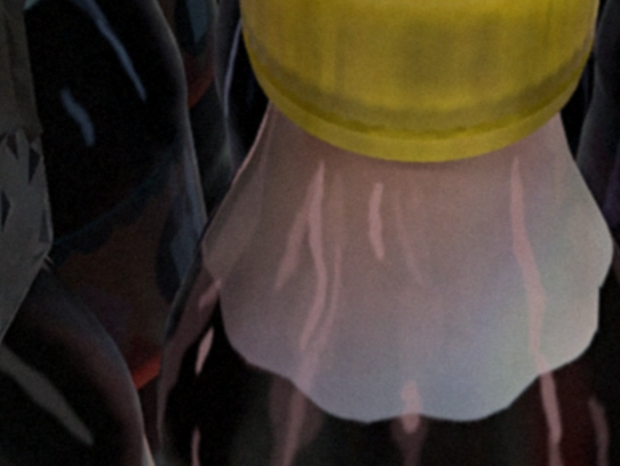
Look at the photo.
The spot at pixel (244,80) sits 165 mm from the camera.
The spot at pixel (548,61) sits 85 mm from the camera.
The spot at pixel (321,26) sits 81 mm from the camera.
The spot at pixel (79,32) sits 152 mm from the camera.
The spot at pixel (281,266) sits 107 mm from the camera.
The spot at pixel (45,151) sits 155 mm from the camera.
Relative to the camera, the spot at pixel (475,401) sits at a depth of 107 mm.
The spot at pixel (45,151) and the spot at pixel (281,266) sit about 59 mm from each other.
